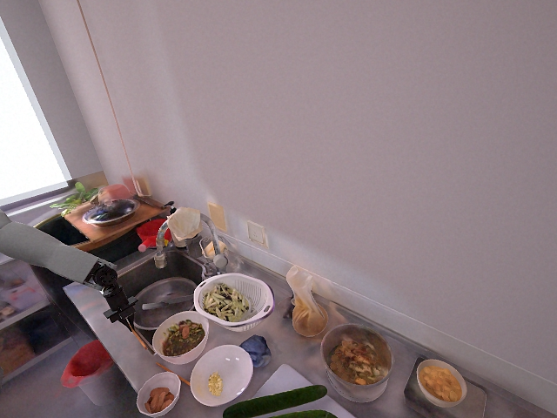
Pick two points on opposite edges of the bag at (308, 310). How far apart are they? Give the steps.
Physical size ≈ 21.2 cm
Endpoints: (303, 270), (312, 335)
Size in pixels = sqrt((312 - 303)^2 + (335 - 270)^2) = 66 px
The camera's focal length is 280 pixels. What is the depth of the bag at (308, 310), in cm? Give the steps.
Depth = focal length * physical size / size in pixels = 280 * 21.2 / 66 = 89.9 cm
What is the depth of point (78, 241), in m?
1.847
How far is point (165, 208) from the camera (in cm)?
161.1
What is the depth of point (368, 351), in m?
0.845
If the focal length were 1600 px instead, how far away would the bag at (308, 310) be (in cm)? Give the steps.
Depth = focal length * physical size / size in pixels = 1600 * 21.2 / 66 = 513.9 cm
